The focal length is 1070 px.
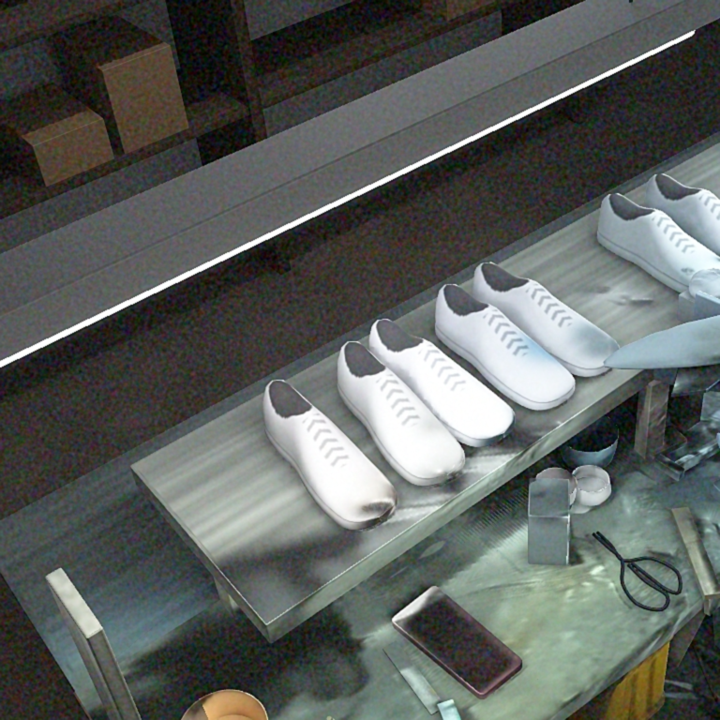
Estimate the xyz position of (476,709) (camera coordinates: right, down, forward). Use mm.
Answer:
(159, 476, 1458)

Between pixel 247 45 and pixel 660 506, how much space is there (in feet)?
5.886

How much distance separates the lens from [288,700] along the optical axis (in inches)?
59.01

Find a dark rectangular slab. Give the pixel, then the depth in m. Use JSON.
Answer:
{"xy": [453, 633], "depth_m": 1.540}

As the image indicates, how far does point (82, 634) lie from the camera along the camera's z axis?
111.1cm

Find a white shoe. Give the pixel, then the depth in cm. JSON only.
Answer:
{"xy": [533, 376], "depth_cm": 160.8}

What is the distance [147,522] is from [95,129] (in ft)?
4.451

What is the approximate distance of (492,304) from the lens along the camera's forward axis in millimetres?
1749

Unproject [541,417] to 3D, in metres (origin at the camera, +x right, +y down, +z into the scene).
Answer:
(0.270, 0.086, 1.595)

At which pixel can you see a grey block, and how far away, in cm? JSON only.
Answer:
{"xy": [554, 531], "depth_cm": 158.0}

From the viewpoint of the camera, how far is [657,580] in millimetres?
1590

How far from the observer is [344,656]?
154.5 centimetres

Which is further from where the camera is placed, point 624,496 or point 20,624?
point 20,624

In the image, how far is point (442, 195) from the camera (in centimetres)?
361.3

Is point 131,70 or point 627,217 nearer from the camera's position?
point 627,217

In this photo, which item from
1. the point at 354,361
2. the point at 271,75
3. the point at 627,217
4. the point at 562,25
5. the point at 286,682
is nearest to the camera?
the point at 562,25

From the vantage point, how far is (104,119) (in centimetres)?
286.8

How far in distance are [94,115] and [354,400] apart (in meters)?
1.528

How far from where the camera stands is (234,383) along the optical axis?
2.977 m

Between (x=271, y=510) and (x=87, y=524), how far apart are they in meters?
0.447
